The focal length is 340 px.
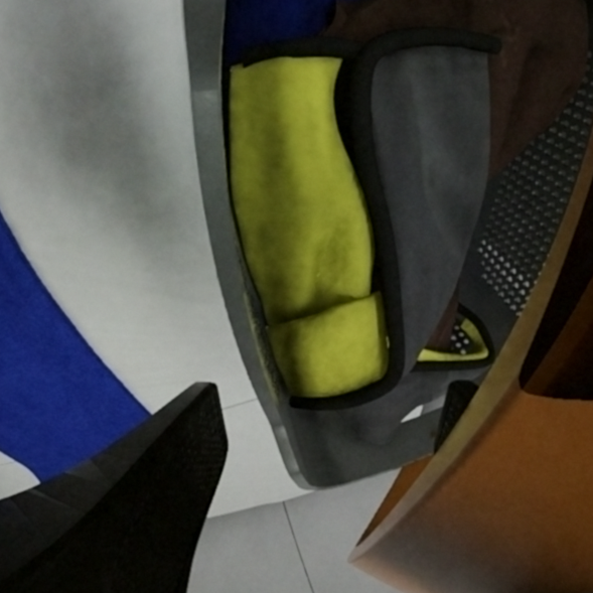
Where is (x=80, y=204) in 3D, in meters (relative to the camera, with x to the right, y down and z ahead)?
(-0.175, -0.075, 0.232)

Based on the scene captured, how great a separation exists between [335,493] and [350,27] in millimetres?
1056

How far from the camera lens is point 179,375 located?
394 mm

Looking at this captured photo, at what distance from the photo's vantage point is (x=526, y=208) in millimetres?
254

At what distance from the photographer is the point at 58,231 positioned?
0.782 feet

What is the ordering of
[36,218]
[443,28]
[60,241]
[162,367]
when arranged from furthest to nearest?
[162,367], [60,241], [36,218], [443,28]

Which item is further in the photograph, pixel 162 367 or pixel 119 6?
pixel 162 367

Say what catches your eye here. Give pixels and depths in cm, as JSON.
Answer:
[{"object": "grey yellow cloth", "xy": [292, 212], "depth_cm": 15.8}]

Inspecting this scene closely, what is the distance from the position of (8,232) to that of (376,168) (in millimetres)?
291

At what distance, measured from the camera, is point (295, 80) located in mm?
113

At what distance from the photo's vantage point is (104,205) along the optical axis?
24.0 centimetres

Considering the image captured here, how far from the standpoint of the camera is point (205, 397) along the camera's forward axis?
0.073 m

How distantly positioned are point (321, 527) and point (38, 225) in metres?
0.983

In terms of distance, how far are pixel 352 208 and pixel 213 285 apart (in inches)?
7.82

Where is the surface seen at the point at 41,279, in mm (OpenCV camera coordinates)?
(-238, -20, 259)

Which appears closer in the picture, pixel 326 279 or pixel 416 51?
pixel 416 51

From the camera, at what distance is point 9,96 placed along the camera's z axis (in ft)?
0.511

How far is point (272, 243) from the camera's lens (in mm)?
172
